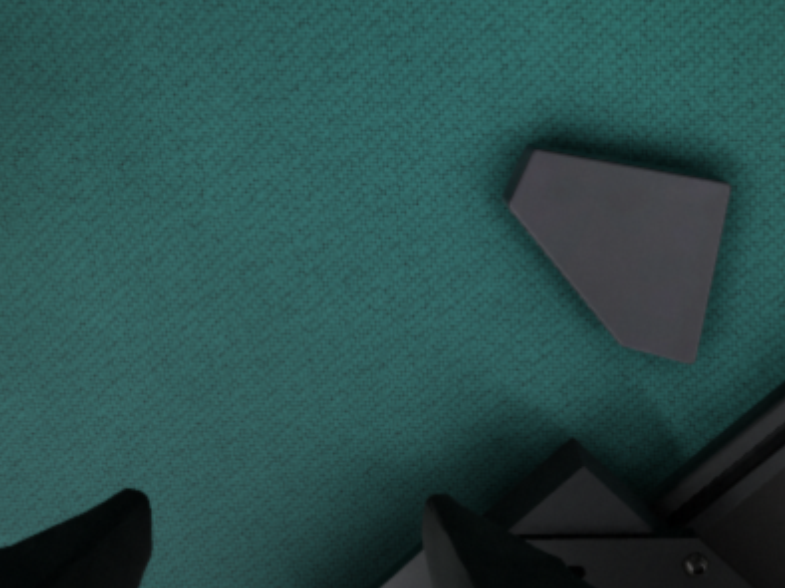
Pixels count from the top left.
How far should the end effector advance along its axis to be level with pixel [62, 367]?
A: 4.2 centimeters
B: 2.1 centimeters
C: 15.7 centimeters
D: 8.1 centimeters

C

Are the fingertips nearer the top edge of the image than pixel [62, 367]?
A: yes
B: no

B

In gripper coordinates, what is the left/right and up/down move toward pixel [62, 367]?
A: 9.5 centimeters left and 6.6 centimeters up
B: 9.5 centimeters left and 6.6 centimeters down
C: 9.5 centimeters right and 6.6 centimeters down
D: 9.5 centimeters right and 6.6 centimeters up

B

